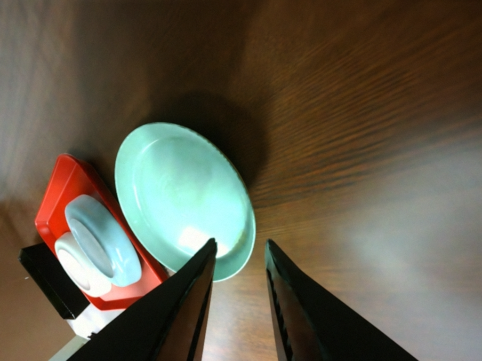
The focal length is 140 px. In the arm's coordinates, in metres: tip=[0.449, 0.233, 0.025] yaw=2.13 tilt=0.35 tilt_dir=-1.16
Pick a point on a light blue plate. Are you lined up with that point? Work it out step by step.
Light blue plate: pixel (115, 254)
Where the gripper would land: (253, 221)
Offset right in the image ≈ -0.199 m
Offset up in the image ≈ -0.098 m
Image right, in the arm's axes = (cos(yaw), sin(yaw)) = (cos(2.13), sin(2.13)) = (-0.531, 0.848)
Image up, in the arm's axes = (-sin(yaw), cos(yaw)) = (-0.848, -0.531)
Move = offset right * image right + offset up * image up = -0.199 * (-0.531, 0.848) + (-0.098) * (-0.848, -0.531) = (0.189, -0.117) m
New position = tip + move = (0.449, 0.233) + (0.189, -0.117) = (0.638, 0.116) m
Distance to move = sqrt(0.189^2 + (-0.117)^2) = 0.222 m
Lined up (within 0.02 m)? 0.222 >= 0.02, so no
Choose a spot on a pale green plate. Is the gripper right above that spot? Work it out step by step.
Pale green plate: pixel (165, 173)
Where the gripper would land: (253, 221)
Offset right in the image ≈ -0.116 m
Offset up in the image ≈ 0.023 m
Image right, in the arm's axes = (cos(yaw), sin(yaw)) = (cos(2.13), sin(2.13)) = (-0.531, 0.848)
Image up, in the arm's axes = (-sin(yaw), cos(yaw)) = (-0.848, -0.531)
Move = offset right * image right + offset up * image up = -0.116 * (-0.531, 0.848) + 0.023 * (-0.848, -0.531) = (0.042, -0.111) m
New position = tip + move = (0.449, 0.233) + (0.042, -0.111) = (0.491, 0.122) m
Distance to move = sqrt(0.042^2 + (-0.111)^2) = 0.119 m
Lined up (within 0.02 m)? 0.119 >= 0.02, so no
